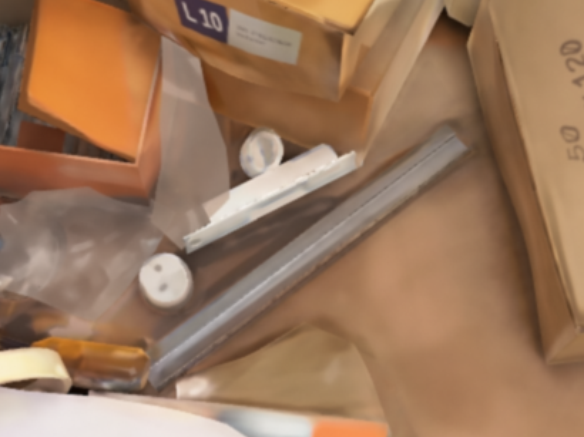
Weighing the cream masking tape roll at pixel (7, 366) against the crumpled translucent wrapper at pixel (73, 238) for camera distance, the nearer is the cream masking tape roll.
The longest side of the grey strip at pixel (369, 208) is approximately 26.3 centimetres.
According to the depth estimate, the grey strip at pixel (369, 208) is 65.6 centimetres from the camera.
